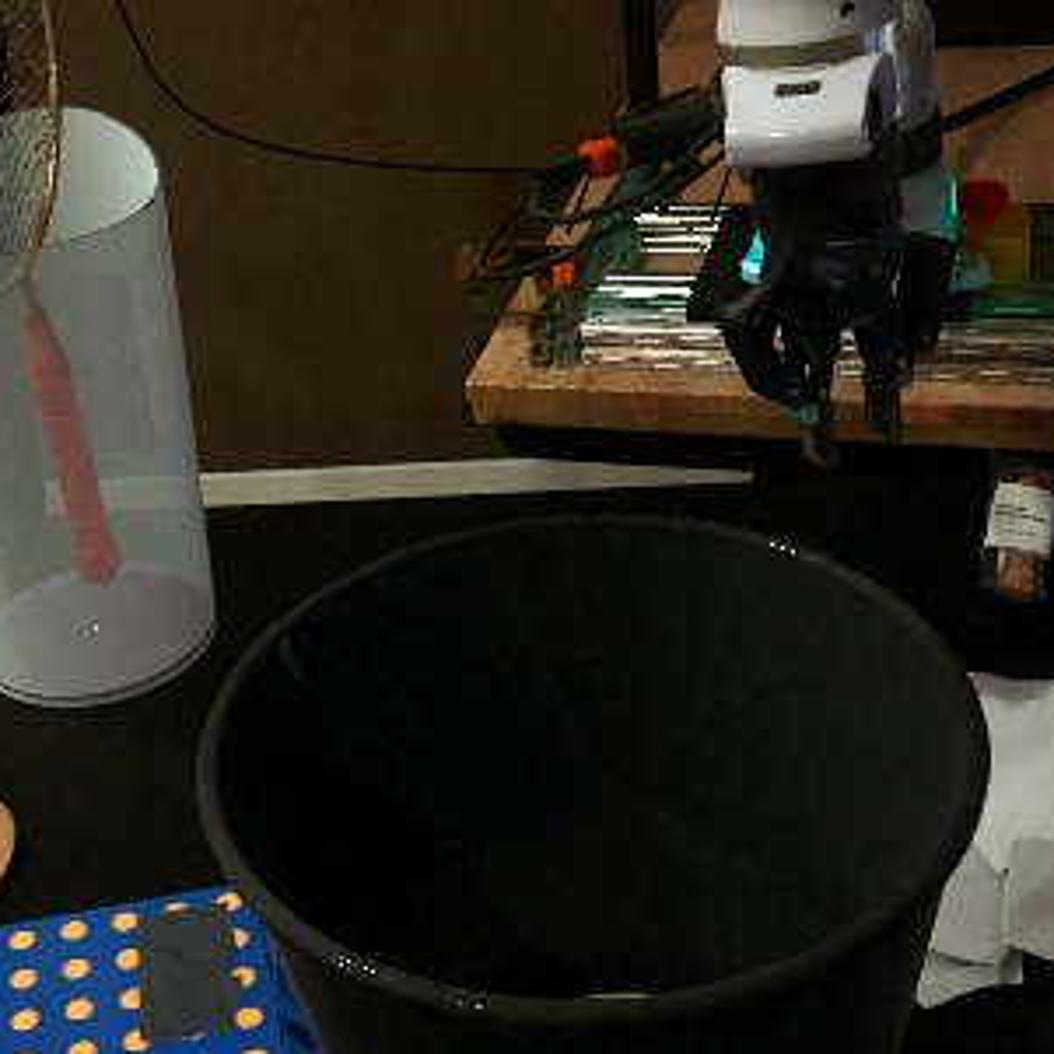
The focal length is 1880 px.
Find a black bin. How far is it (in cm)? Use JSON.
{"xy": [667, 747], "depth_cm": 81.0}
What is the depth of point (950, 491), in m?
1.270
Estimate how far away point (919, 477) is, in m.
1.291
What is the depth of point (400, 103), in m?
2.511
